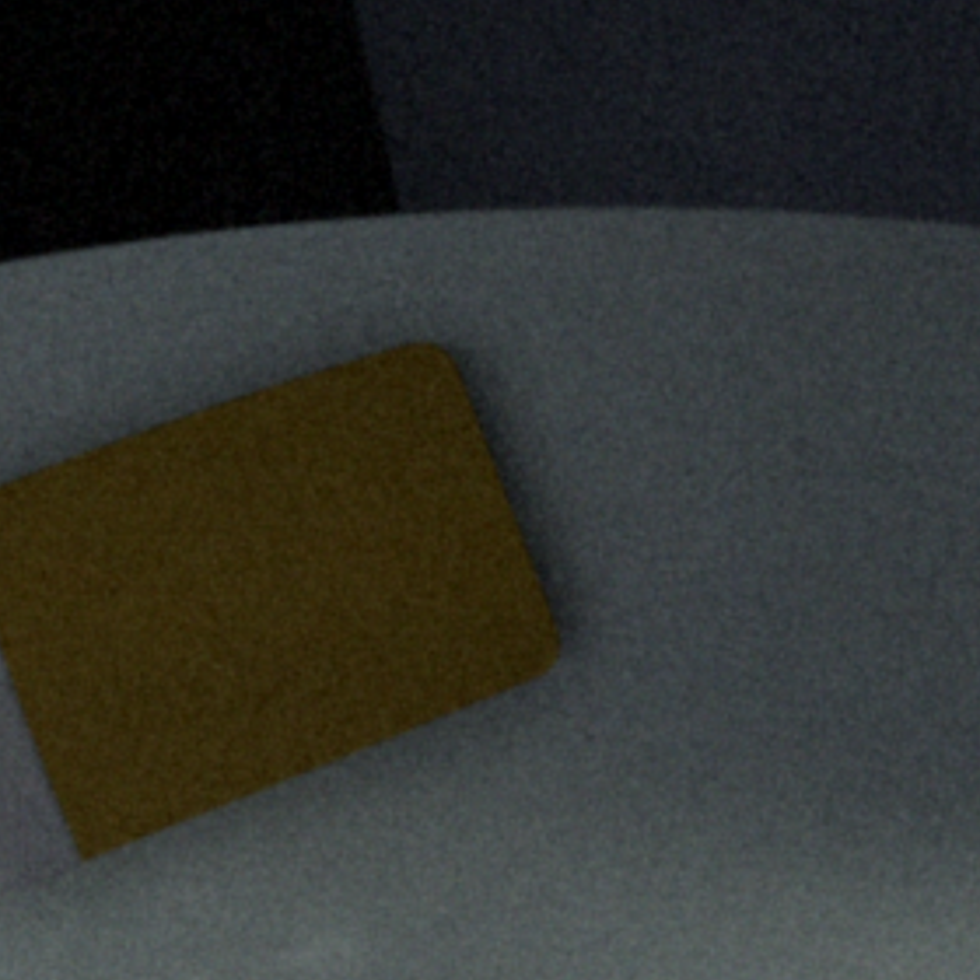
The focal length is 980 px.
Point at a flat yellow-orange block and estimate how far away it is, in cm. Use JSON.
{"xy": [246, 607], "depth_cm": 9.7}
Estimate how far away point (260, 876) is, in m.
0.101
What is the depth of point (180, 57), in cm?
46.8
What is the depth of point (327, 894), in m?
0.103
